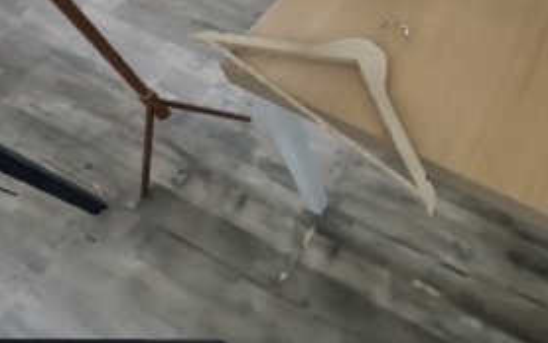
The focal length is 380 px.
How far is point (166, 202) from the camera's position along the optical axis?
1.417 metres

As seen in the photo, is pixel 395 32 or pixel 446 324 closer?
pixel 395 32

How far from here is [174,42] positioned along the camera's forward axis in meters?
1.704

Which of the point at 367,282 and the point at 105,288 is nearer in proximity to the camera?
the point at 367,282

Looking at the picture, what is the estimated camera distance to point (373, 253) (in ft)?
3.849

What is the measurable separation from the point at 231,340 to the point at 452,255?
0.678 meters

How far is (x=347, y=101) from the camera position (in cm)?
54.3

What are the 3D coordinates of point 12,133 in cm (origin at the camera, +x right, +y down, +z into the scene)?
(-82.4, -15.5, 166.8)

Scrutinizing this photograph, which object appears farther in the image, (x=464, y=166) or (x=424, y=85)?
(x=424, y=85)

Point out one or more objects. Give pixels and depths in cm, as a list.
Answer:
- light wooden clothes hanger [359, 52]: 55.6 cm

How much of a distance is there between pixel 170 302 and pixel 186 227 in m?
0.217

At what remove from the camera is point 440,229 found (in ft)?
3.745

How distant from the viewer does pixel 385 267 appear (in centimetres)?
114.8

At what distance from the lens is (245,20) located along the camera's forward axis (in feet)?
5.513

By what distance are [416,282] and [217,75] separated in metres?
1.062

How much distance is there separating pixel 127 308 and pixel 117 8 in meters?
1.230

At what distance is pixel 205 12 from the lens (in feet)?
5.715

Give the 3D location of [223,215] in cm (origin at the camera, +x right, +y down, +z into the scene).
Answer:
(-11.7, 13.1, 134.8)
